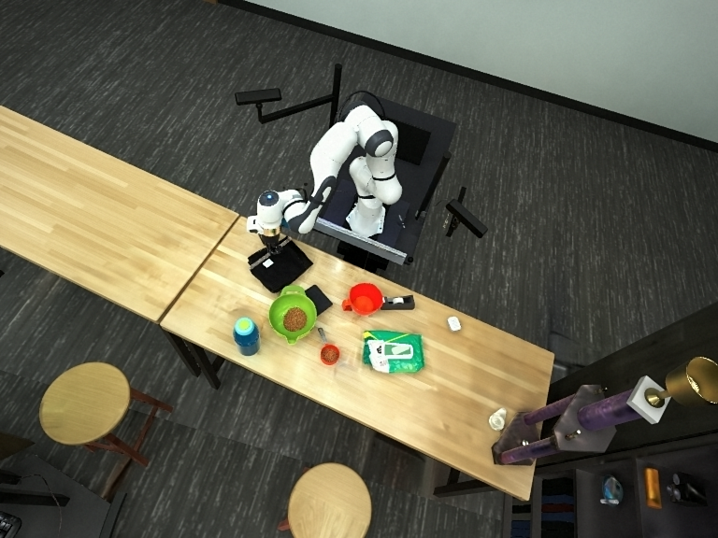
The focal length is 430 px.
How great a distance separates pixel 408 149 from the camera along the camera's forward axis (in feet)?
7.571

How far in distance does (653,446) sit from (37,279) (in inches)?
128.70

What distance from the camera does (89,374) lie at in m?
1.796

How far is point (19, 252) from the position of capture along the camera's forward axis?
5.618 feet

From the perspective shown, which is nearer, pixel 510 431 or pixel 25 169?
pixel 510 431

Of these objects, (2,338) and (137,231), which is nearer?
(137,231)

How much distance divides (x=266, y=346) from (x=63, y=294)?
175.2 cm

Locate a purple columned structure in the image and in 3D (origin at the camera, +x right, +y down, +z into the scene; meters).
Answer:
(582, 408), at (0.646, 0.403, 1.228)

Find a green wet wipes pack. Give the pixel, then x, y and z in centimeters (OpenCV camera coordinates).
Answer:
(383, 359), at (9.7, 35.3, 166.4)

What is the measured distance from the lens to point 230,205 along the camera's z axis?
314.3cm

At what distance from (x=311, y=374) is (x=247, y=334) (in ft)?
1.031

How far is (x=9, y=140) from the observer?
6.495 ft

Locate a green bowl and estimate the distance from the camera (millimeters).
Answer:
(291,307), 1739 millimeters

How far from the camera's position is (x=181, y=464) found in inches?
88.87

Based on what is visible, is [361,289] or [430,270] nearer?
[361,289]

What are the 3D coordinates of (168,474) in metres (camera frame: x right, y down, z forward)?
(-0.994, 1.078, 2.225)

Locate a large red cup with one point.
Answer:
(369, 298)

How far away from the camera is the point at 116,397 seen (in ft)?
5.794

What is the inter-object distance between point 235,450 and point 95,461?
69.7cm

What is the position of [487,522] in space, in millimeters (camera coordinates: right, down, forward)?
(707, 1395, 2340)

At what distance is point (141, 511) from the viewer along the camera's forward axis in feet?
6.984
